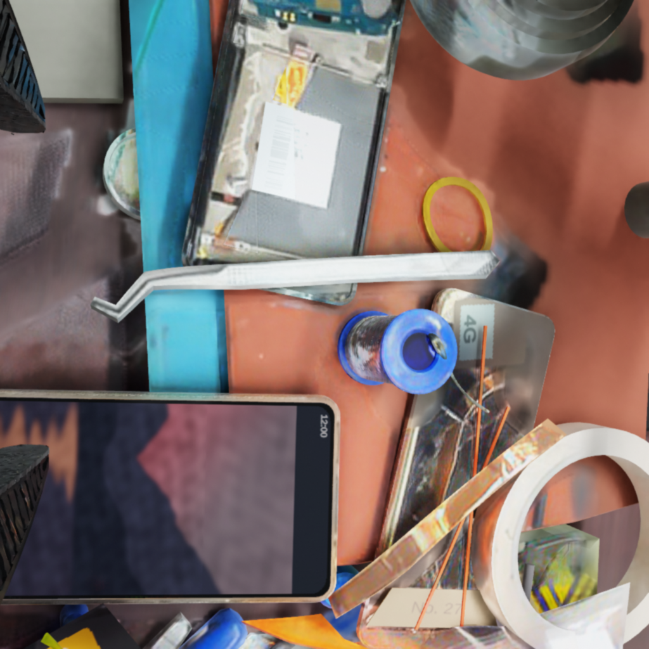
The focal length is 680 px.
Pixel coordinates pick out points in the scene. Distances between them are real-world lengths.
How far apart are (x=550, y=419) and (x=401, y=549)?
0.099 m

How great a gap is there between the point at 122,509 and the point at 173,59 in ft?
0.579

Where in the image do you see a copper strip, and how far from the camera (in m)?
[450,511], 0.277 m

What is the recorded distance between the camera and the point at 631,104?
337 mm

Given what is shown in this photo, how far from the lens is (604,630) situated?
299 millimetres

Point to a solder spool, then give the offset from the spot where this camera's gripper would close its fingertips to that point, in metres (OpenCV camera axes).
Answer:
[417, 345], offset (0.111, 0.017, 0.056)

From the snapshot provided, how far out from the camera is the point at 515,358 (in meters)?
0.305

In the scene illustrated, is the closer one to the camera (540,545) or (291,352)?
(291,352)

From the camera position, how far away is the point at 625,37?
335 mm

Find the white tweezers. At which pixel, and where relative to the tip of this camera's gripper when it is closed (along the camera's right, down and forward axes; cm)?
(242, 273), offset (4.6, -0.9, 6.0)

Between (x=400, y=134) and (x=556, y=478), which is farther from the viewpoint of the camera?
(x=556, y=478)

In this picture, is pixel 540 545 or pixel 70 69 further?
pixel 540 545

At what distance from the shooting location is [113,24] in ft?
0.911

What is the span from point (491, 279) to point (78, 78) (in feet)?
0.637

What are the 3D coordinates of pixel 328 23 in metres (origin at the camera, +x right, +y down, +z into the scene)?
(0.002, -0.122, 0.276)

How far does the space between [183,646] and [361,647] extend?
3.00 inches

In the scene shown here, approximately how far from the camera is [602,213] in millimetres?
331

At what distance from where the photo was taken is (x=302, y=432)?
263 mm

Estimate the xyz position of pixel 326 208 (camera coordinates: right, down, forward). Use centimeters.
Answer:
(0.1, -4.7, 27.6)

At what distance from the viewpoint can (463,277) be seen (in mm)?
290

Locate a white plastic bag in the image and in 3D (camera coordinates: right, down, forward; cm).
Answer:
(598, 631), at (12.0, 13.5, 29.9)
